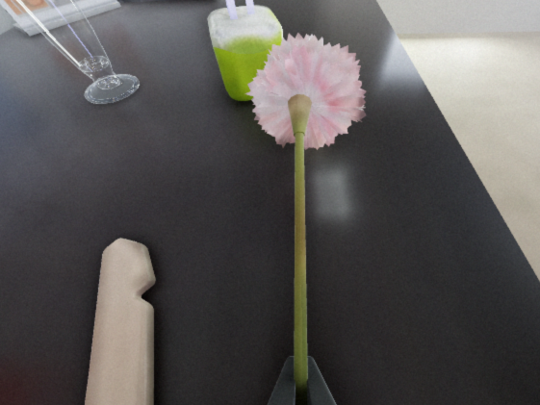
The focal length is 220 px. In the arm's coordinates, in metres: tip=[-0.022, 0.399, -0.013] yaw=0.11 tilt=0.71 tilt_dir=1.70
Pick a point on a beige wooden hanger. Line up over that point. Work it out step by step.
Beige wooden hanger: pixel (126, 365)
Where the gripper would land: (299, 363)
Gap right in the picture ~ -0.081 m
Gap up in the picture ~ 0.000 m
Picture right, in the arm's axes = (cos(yaw), sin(yaw)) = (cos(0.11), sin(0.11)) = (0.994, 0.110)
Picture up, in the arm's axes = (-sin(yaw), cos(yaw)) = (-0.110, 0.994)
Move = gap right * picture right + gap up * picture up = -0.081 * (0.994, 0.110) + 0.000 * (-0.110, 0.994) = (-0.081, -0.009) m
Target = tip + move = (-0.022, 0.399) + (-0.081, -0.009) = (-0.103, 0.390) m
Length of the move = sqrt((-0.081)**2 + (-0.009)**2) = 0.081 m
Already lined up (within 0.02 m)? 0.081 >= 0.02, so no
